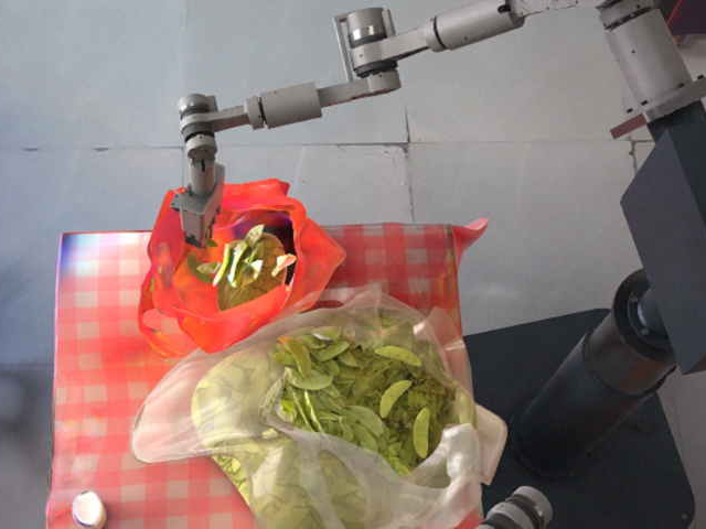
Can you tell how far the loose pea pod at pixel (313, 386) is from the camera, in m? No need to be exact. Return JSON. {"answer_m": 1.9}
Can you tell how far point (400, 256) is from the camera, in m? No need to be exact. Return JSON. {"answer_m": 2.1}
Can you tell how far point (417, 111) is from the camera, in m? No need to be exact. Return JSON. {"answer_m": 3.1}
